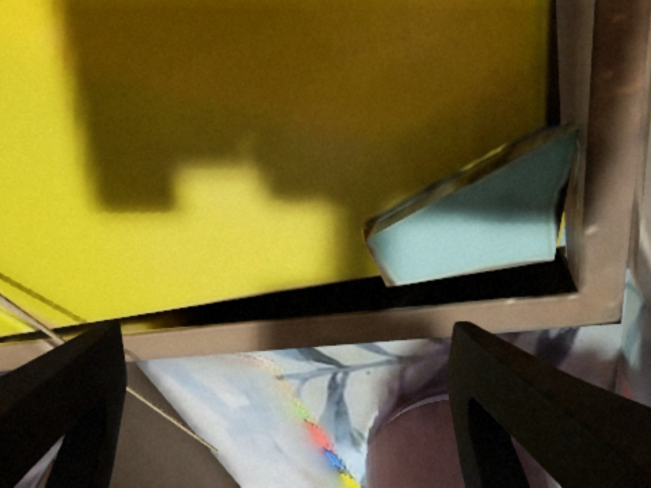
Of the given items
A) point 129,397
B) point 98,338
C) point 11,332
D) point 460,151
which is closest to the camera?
point 98,338

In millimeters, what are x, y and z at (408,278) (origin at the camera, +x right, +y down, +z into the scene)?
(21, 9, 177)

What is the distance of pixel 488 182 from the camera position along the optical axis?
16.2 cm

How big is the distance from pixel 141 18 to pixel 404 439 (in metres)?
0.201

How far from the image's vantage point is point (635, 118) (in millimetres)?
151

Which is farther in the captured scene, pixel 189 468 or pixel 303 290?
pixel 189 468

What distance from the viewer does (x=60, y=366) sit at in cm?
9.4

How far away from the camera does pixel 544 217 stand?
0.169 m

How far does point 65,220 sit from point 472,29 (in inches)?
4.08

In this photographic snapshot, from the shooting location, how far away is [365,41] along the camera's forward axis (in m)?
0.146

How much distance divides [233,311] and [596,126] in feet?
0.327

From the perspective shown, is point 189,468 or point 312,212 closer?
point 312,212

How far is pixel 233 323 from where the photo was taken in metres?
0.183

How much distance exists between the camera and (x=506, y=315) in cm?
17.8

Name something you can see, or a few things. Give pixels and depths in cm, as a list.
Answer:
- pale blue tile shard (455, 220): 16.8 cm

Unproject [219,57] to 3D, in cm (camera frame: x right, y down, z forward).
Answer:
(-2.3, -4.0, 14.6)

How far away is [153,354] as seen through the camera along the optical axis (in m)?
0.189

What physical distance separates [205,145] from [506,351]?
84 millimetres
